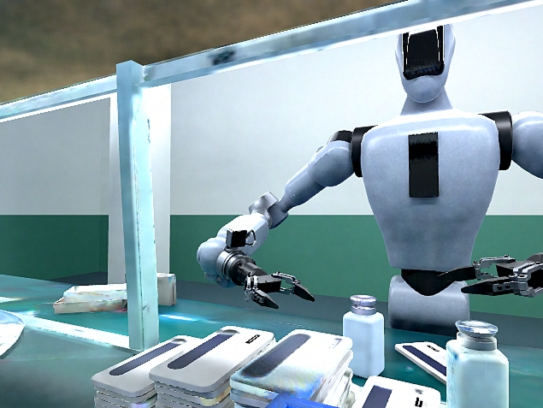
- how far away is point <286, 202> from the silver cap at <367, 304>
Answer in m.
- The silver cap at <367, 304> and point <286, 202> are 0.602 m apart.
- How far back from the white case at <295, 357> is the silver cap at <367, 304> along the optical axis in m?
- The range offset of the silver cap at <367, 304> beyond the white case at <295, 357> is 0.172 m.
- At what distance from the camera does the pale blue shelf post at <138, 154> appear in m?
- The z-distance from the camera to the pale blue shelf post at <138, 154> is 0.620 m.
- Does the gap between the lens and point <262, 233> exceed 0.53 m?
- yes
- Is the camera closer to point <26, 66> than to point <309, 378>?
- no
